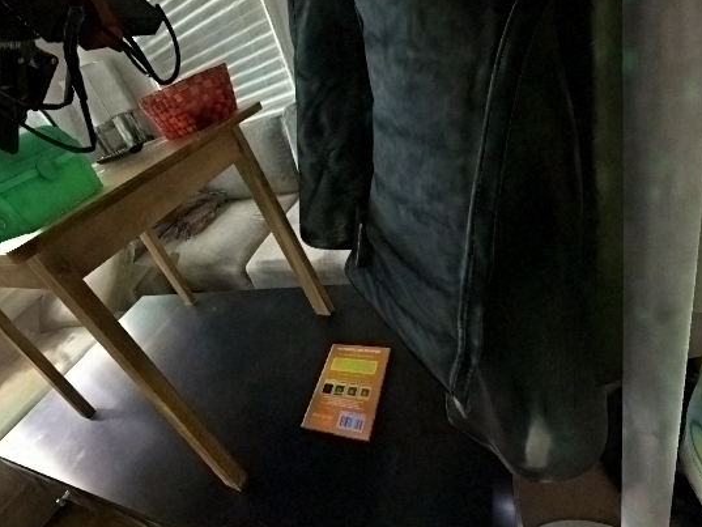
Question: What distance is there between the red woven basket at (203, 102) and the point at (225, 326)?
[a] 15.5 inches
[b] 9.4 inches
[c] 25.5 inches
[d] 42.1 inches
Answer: [c]

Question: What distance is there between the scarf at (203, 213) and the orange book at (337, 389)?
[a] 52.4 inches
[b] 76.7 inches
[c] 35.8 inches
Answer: [a]

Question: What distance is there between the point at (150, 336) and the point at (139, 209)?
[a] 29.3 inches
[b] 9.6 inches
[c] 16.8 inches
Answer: [a]

